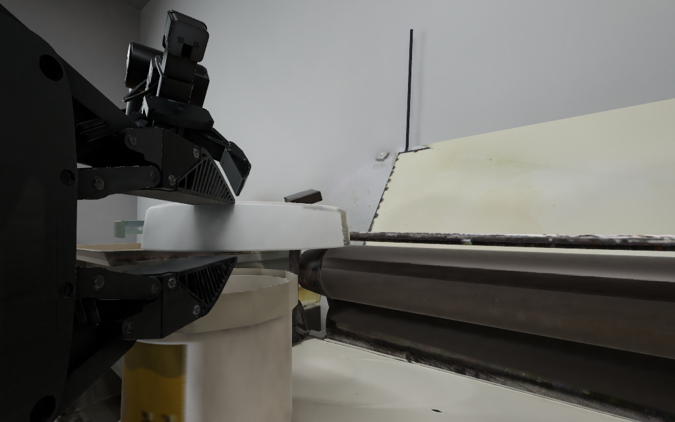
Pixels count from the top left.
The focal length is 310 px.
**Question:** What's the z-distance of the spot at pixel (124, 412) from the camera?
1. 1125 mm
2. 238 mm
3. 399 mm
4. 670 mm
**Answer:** 2. 238 mm

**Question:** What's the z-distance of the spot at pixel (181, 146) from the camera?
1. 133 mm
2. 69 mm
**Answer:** 1. 133 mm

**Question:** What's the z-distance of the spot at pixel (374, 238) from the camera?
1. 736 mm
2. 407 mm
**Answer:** 2. 407 mm

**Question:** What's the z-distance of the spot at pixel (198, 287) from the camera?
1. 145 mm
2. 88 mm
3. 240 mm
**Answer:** 1. 145 mm

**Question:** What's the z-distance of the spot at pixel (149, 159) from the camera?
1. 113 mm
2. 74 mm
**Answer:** 1. 113 mm

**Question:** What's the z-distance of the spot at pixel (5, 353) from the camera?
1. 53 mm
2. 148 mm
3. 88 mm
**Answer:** 1. 53 mm

